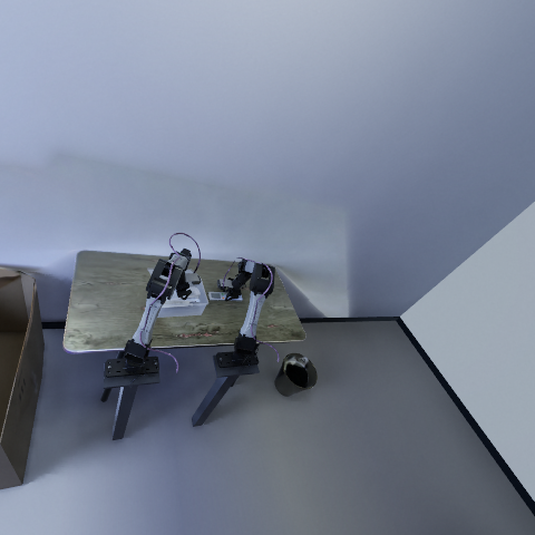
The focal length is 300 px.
**Question:** Edge to edge, how wide is the waste bin? Use feet.
**Answer:** 1.1 feet

